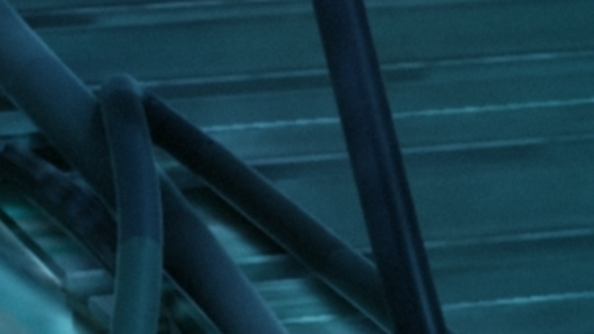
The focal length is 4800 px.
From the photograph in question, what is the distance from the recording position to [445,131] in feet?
2.543

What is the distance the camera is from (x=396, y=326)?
662 millimetres

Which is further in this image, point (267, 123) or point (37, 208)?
point (267, 123)

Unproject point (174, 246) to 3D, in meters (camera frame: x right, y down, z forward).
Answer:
(-0.018, 0.011, 0.688)

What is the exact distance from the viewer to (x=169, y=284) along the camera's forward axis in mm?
675

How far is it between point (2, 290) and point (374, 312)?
0.182ft

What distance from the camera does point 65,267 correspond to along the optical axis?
703mm

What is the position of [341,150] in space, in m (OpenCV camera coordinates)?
(0.007, -0.003, 0.763)

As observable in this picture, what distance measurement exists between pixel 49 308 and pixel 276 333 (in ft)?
0.161

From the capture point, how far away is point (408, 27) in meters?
0.832

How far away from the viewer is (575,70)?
823 millimetres

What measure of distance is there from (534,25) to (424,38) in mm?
22

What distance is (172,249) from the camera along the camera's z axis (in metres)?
0.688

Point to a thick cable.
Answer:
(63,128)

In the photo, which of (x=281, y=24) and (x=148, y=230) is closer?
(x=148, y=230)

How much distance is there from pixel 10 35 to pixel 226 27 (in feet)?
0.266

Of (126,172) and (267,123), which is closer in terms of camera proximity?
(126,172)

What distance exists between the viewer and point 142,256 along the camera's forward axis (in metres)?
0.667
